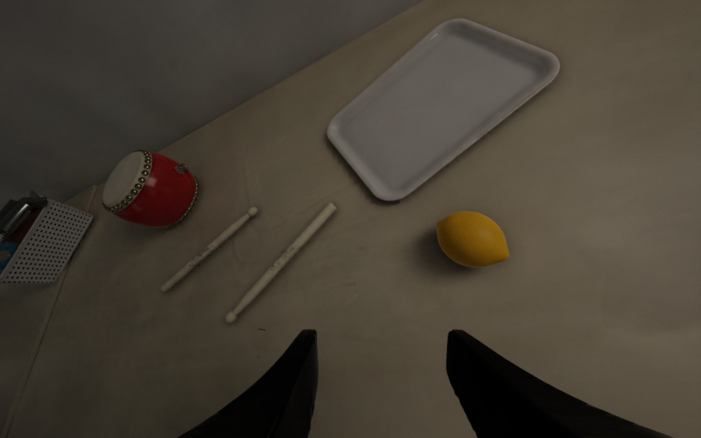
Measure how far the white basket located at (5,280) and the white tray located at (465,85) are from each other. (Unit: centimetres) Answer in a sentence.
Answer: It comes to 100 cm.
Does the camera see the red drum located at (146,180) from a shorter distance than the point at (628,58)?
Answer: no
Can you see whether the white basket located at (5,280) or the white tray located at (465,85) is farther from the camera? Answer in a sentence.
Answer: The farther one is the white basket.
